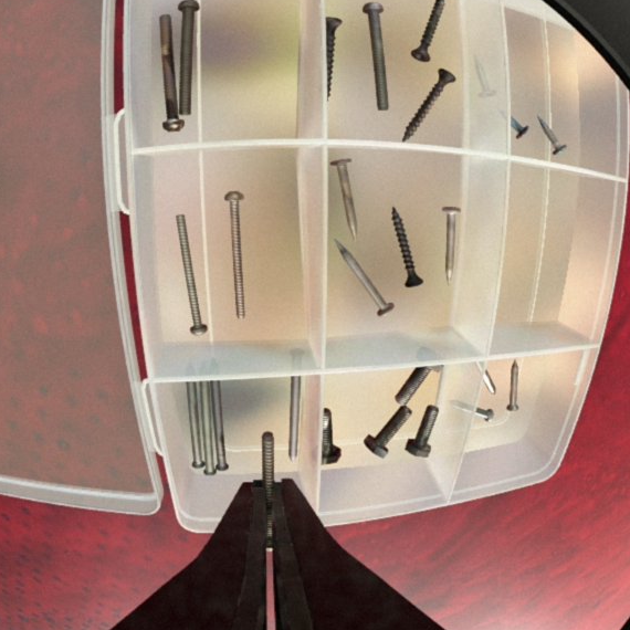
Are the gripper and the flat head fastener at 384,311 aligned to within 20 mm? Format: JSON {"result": false}
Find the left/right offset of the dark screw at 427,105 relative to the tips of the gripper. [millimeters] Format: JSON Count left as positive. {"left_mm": -48}
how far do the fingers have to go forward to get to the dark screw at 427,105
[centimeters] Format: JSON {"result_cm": 4.8}
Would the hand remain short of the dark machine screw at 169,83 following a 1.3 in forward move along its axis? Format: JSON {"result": true}
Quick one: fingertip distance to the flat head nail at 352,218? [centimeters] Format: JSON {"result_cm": 8.1}
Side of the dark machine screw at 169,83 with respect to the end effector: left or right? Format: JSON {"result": "left"}
